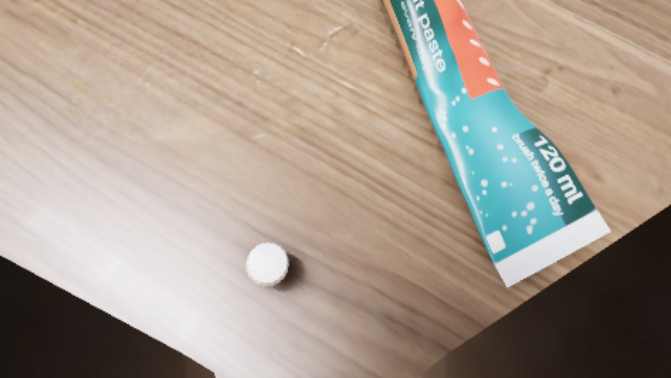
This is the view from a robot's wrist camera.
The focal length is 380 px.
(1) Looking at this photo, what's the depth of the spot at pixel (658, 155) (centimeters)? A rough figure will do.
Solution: 20cm from the camera.
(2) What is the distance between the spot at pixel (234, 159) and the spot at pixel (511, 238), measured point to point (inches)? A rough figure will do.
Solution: Around 5in.
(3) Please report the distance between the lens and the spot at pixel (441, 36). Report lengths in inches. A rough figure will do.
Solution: Somewhere near 7in.
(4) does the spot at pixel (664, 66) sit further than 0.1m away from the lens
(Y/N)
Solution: Y
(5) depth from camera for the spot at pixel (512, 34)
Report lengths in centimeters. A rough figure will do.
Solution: Estimated at 22cm.
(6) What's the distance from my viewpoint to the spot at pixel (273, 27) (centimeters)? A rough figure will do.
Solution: That's 20cm.
